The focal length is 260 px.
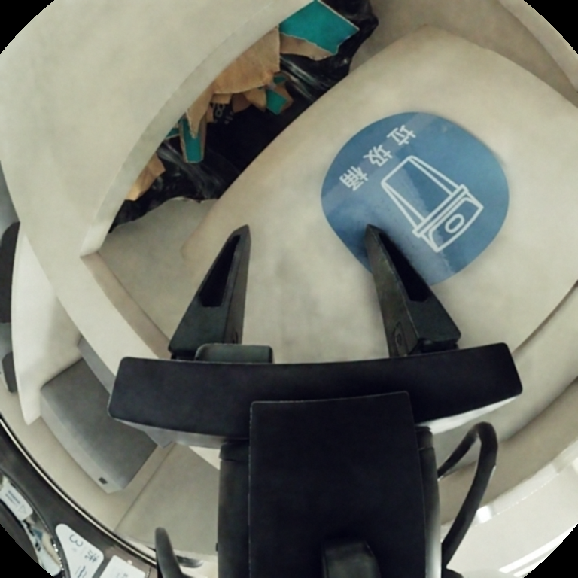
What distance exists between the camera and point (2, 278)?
0.299 m

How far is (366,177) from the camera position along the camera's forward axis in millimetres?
129

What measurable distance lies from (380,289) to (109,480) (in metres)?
0.684

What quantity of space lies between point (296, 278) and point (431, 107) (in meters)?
0.135

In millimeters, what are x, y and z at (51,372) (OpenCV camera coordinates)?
(-539, 191, 383)

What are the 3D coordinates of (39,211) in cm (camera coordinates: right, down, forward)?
(-18.0, -5.6, 11.6)

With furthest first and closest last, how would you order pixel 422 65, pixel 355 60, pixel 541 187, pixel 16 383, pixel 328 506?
pixel 16 383, pixel 355 60, pixel 422 65, pixel 541 187, pixel 328 506

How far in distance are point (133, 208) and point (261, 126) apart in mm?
344

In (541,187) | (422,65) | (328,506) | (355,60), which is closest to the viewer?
(328,506)

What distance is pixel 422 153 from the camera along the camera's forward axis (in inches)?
4.45

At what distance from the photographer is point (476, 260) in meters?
0.098

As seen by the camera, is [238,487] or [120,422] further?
[120,422]

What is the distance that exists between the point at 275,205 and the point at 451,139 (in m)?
0.115

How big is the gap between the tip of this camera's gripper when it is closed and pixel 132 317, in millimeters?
106

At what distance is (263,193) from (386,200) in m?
0.081

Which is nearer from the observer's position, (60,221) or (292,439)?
(292,439)

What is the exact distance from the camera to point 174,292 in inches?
9.17

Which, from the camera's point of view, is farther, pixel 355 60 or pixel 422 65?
pixel 355 60

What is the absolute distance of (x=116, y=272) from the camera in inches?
7.35

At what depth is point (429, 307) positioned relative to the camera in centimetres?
7.7

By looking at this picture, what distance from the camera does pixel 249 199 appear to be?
0.169m

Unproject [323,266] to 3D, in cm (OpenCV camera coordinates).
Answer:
(1.8, -1.2, 13.7)

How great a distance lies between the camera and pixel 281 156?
0.524 feet

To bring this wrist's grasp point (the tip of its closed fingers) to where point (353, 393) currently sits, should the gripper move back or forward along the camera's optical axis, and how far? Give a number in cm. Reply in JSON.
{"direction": "back", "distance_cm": 7.2}

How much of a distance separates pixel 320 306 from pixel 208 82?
13.0 centimetres

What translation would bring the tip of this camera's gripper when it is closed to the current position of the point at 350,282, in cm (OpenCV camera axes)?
(2.3, 2.3, 0.8)

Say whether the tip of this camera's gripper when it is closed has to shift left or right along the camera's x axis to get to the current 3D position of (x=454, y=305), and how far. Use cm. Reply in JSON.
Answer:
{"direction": "right", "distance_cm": 6.9}
